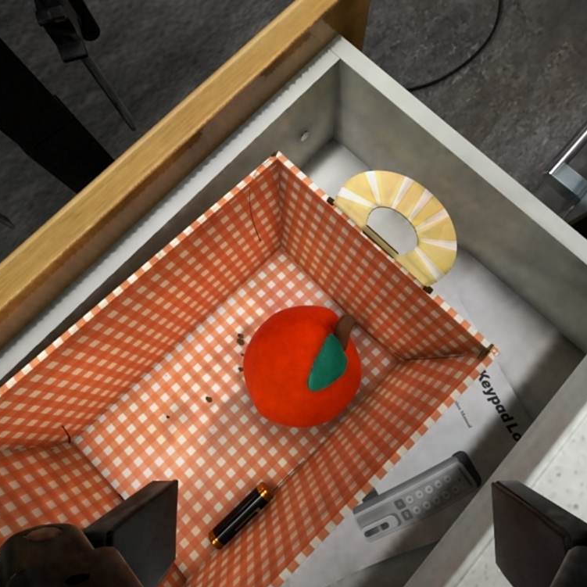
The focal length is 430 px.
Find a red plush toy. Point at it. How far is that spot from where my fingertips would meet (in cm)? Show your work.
Where the fingertips would meet: pixel (334, 506), depth ≈ 12.4 cm
Red plush toy: pixel (284, 387), depth ≈ 25.4 cm
Forward = object depth - fingertip depth = 25.4 - 12.4 = 13.0 cm
Right of the fingertips ≈ -2.7 cm
Down from the fingertips ≈ -0.8 cm
Total distance = √(forward² + right² + down²) = √(13.0² + (-2.7)² + (-0.8)²) = 13.3 cm
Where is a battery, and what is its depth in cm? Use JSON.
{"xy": [256, 505], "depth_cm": 29.5}
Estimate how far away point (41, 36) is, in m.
1.179
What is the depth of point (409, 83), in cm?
119.7
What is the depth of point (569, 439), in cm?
18.1
